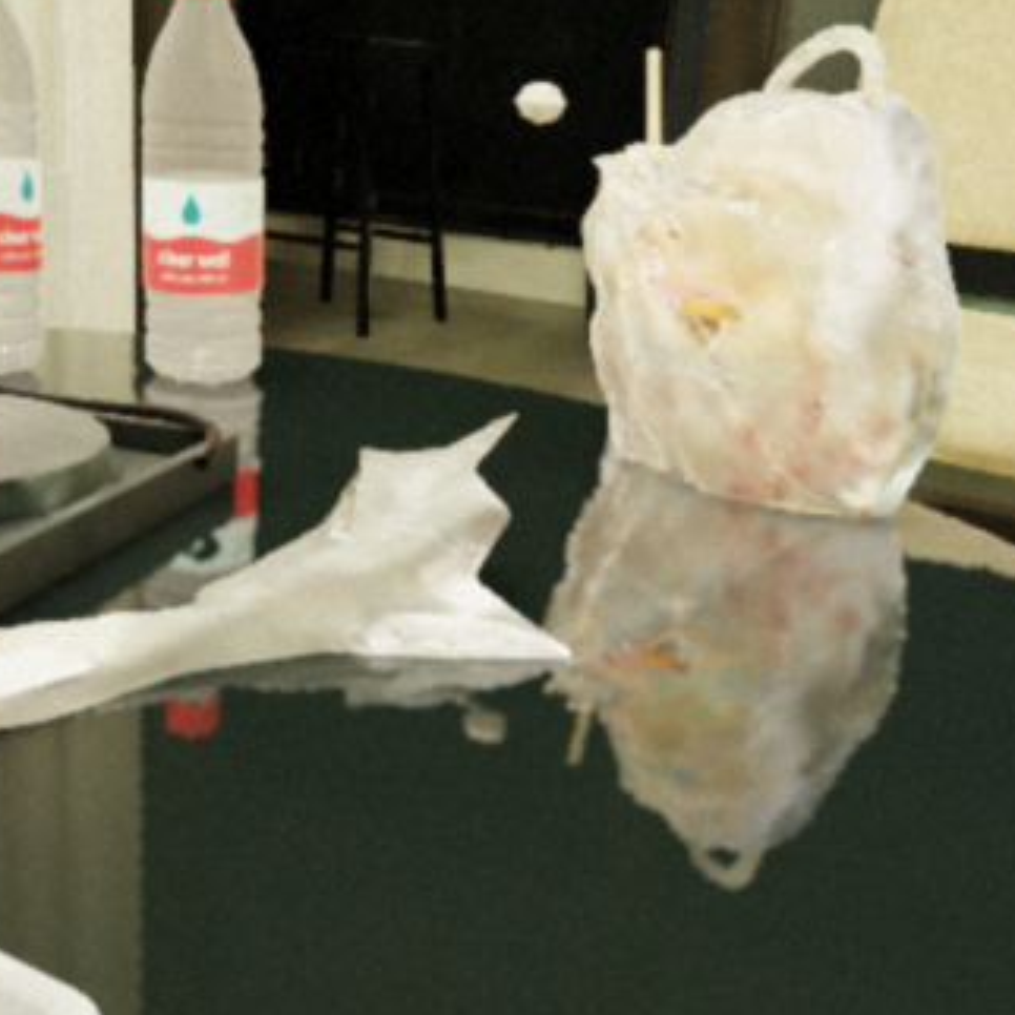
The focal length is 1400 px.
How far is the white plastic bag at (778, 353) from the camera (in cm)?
56.0
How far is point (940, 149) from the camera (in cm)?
166.6
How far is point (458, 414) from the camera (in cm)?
70.6
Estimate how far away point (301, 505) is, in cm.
53.8
